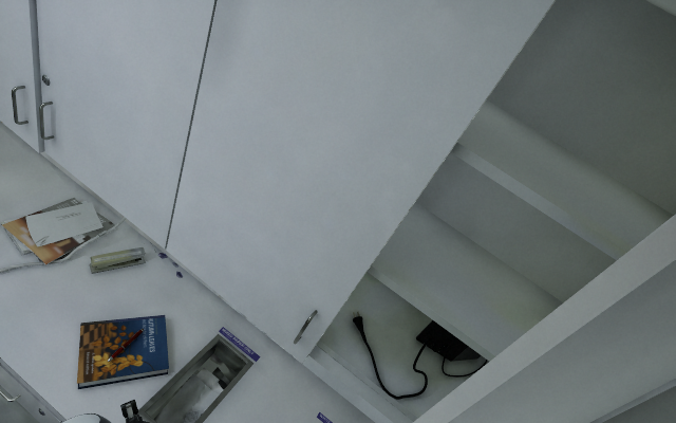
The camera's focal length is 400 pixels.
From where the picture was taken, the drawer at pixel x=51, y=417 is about 114 centimeters away.
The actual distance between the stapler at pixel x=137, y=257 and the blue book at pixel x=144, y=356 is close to 39 centimeters.
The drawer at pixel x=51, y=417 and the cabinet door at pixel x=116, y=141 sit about 83 centimeters from each other.
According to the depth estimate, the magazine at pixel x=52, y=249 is 139 centimeters from the camera.
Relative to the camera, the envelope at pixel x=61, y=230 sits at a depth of 145 centimeters.
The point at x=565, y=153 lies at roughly 77 centimeters from the camera.
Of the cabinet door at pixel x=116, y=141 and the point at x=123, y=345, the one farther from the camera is the point at x=123, y=345.
